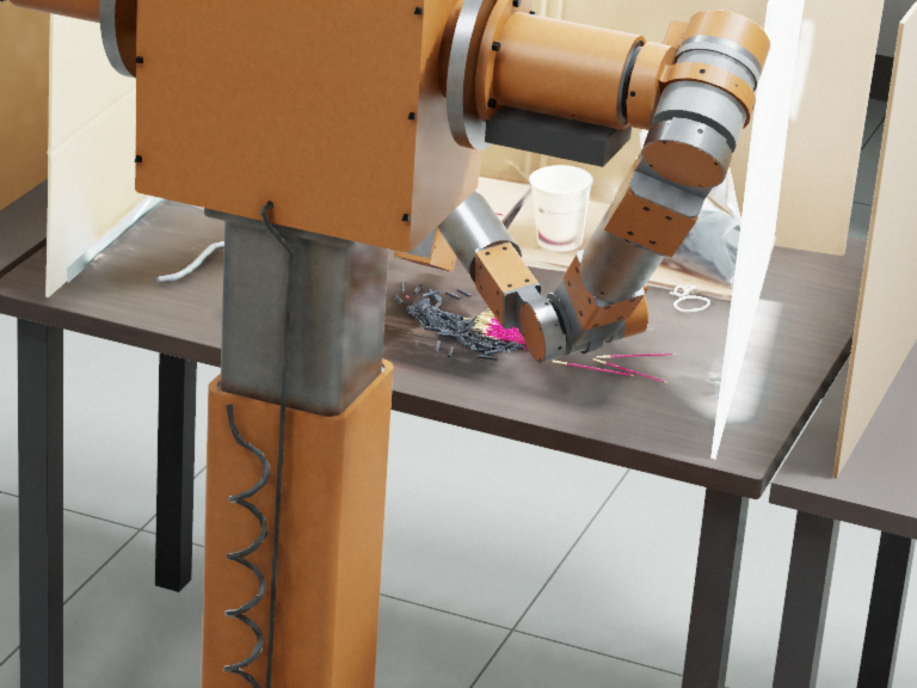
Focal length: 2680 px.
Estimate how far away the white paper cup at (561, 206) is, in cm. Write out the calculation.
Real span ≈ 10.6 cm
Edge pixels: (561, 164), (561, 250)
Apparent span = 250 - 164 = 86 px
Distance = focal length * real span / apparent span = 2680 * 10.6 / 86 = 330.3 cm
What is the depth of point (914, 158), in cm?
278.8
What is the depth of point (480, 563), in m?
4.013
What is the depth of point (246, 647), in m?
2.607
